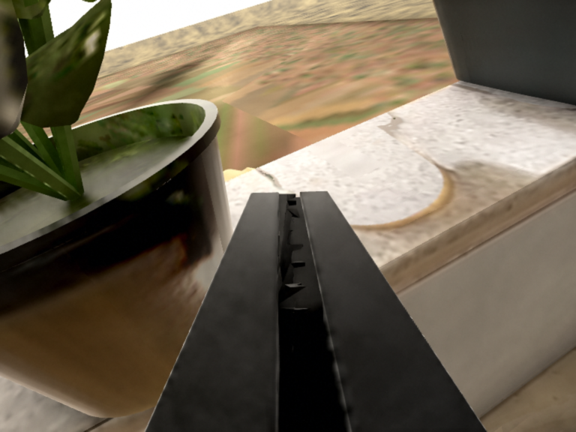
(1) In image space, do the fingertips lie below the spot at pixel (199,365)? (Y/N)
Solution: N
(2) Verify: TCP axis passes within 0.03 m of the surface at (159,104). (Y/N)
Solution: N
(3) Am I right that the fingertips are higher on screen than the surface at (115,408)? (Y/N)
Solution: Y
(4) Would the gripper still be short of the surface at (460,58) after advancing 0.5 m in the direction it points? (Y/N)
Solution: N
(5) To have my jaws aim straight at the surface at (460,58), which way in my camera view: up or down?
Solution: up
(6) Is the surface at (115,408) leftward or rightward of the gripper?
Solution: left
